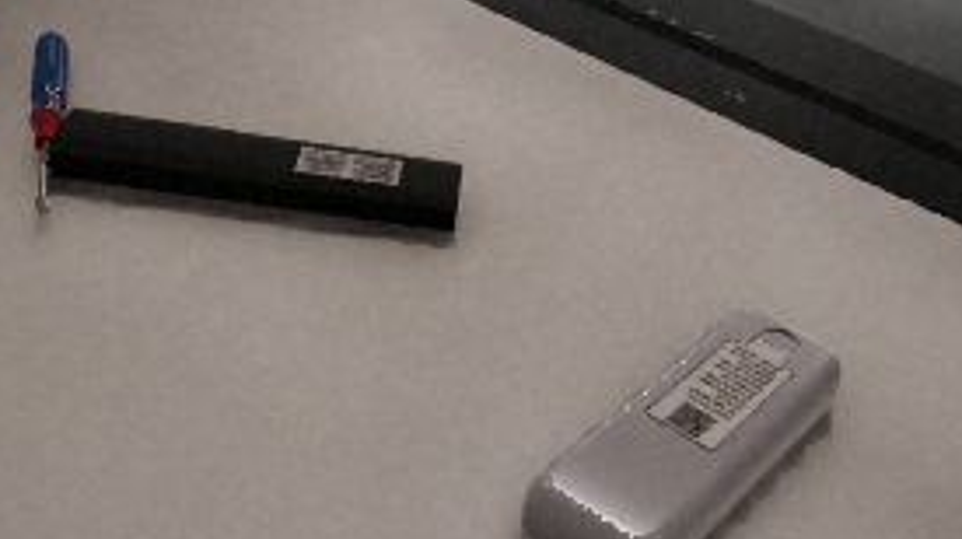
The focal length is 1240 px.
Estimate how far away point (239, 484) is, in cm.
36.7
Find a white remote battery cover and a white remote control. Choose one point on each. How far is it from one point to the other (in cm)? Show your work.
White remote battery cover: at (701, 411), depth ≈ 38.7 cm
White remote control: at (662, 488), depth ≈ 36.0 cm
Difference across the image ≈ 2.8 cm
Depth difference = 38.7 - 36.0 = 2.7 cm
Straight-line distance = sqrt(difference across the image^2 + depth difference^2) = sqrt(2.8^2 + 2.7^2) = 3.9 cm
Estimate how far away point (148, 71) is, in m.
0.542
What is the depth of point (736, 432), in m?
0.383
